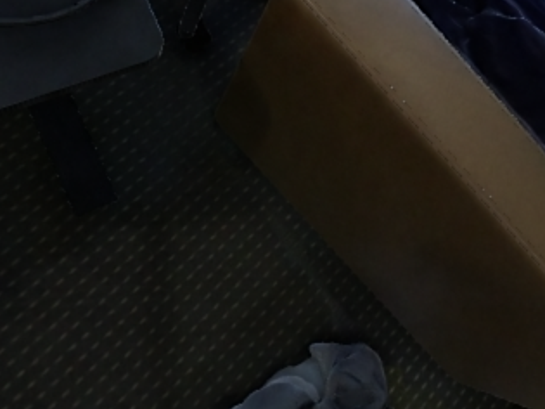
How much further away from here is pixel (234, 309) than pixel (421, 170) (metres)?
0.592
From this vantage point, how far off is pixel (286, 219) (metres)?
1.254
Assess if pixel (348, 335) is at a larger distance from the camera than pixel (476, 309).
Yes.
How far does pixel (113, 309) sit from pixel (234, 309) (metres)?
0.220
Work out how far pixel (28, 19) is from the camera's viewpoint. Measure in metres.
0.430
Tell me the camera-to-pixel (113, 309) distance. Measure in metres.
1.177
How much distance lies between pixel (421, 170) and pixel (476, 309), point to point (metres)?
0.278
